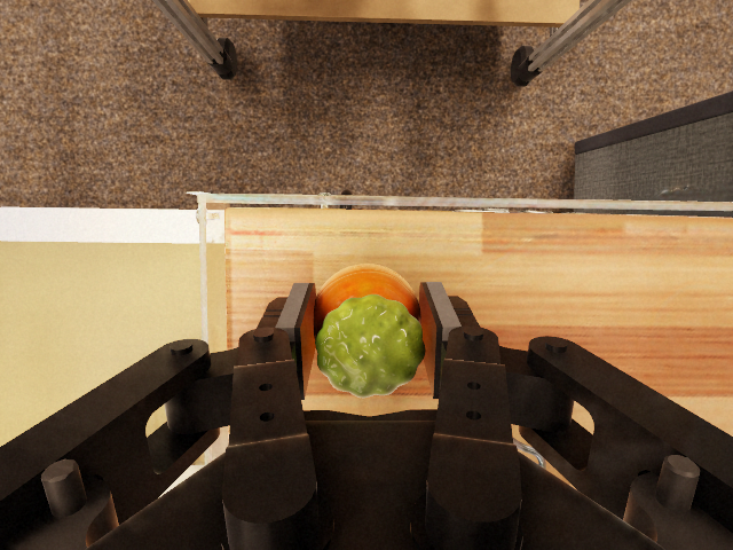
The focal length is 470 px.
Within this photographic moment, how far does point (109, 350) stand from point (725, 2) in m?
0.914

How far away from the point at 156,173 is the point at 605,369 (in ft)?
2.355

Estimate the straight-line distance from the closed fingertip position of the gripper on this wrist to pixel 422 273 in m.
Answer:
0.045

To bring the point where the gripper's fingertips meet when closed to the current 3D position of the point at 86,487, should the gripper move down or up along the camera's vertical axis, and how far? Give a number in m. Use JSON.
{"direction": "down", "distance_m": 0.023}

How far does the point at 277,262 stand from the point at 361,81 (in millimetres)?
575

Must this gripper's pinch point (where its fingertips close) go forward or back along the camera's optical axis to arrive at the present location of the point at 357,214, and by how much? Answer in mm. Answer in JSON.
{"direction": "forward", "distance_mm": 33}

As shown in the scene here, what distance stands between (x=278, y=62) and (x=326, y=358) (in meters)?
0.659

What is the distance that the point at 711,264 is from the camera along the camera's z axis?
19.7cm

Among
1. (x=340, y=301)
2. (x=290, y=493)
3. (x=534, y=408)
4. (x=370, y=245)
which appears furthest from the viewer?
(x=370, y=245)

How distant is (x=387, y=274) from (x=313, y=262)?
0.047 meters

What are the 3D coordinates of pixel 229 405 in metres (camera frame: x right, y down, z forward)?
(-0.033, 0.031, 0.113)

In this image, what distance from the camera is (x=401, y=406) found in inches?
7.84

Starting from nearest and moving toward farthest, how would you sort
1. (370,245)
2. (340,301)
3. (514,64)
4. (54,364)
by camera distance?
(340,301)
(370,245)
(54,364)
(514,64)

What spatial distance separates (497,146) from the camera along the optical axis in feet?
2.328

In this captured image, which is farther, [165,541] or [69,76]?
[69,76]

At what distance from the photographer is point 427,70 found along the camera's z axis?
69.5 centimetres

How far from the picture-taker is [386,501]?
7.0 centimetres

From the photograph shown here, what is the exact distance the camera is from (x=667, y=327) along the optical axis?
199 mm

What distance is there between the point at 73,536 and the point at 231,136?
687 millimetres

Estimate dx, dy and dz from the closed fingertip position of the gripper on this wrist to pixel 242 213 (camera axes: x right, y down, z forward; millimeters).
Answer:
(-50, -38, 32)

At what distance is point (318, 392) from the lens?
0.648 feet

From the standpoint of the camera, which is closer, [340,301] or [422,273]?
[340,301]

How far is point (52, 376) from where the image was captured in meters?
0.295

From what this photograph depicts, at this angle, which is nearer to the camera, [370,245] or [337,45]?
[370,245]

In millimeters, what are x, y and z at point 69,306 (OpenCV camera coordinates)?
(-183, 19, 291)

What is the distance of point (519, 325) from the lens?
7.76 inches

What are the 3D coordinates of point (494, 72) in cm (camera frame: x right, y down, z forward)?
(18.8, -29.8, 69.8)
